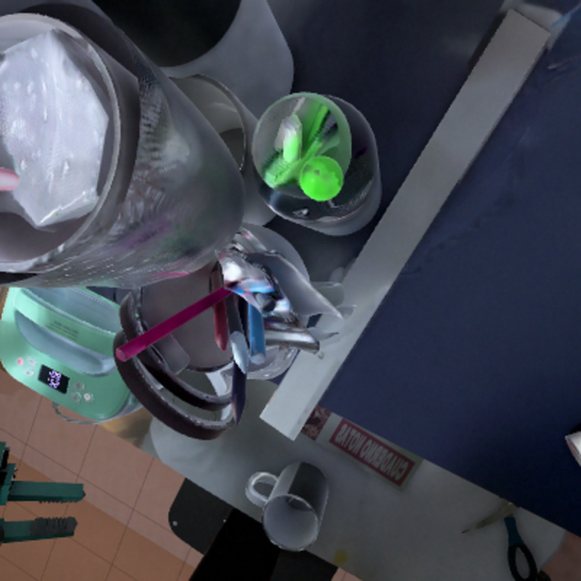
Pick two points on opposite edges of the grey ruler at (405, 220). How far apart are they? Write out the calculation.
Actual size ~ 33.3 cm
Endpoints: (276, 428), (531, 20)
Size in pixels = sqrt((531 - 276)**2 + (428 - 20)**2) = 481 px
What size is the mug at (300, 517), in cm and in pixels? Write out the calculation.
Actual size ~ 11.0 cm
Endpoints: (280, 473), (313, 543)
Size in pixels = sqrt((313 - 280)**2 + (543 - 473)**2) = 77 px
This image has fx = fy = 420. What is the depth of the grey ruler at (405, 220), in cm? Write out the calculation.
Distance from the camera = focal length * actual size / size in pixels = 420 * 33.3 / 481 = 29.1 cm
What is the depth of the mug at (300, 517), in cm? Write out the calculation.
Distance from the camera = focal length * actual size / size in pixels = 420 * 11.0 / 77 = 60.0 cm
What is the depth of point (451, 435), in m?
0.307
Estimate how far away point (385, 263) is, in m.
0.306
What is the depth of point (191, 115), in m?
0.150
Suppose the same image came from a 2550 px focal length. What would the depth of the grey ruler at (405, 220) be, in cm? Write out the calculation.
Distance from the camera = focal length * actual size / size in pixels = 2550 * 33.3 / 481 = 176.5 cm
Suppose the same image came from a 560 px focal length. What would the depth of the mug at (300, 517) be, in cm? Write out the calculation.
Distance from the camera = focal length * actual size / size in pixels = 560 * 11.0 / 77 = 80.0 cm
